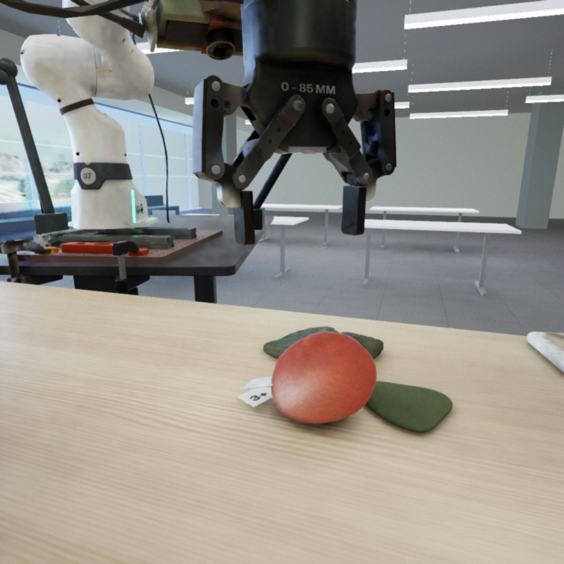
Please determine how far apart the plush toy at 302,372 and the spot at 427,508 are. (Unit: m) Round it. Just the number.
0.11

Where along the depth axis is the plush toy at 302,372, counting from the camera (m)? Round it. Just the number.
0.29

How big is the depth gap between the spot at 104,445 and the spot at 548,486 (m)? Round it. Just the number.
0.04

What distance separates the spot at 316,440 from the camera (m)? Round it. Just the number.
0.29

Depth comparison between the spot at 285,96 and the spot at 460,362: which is farther?
spot at 460,362

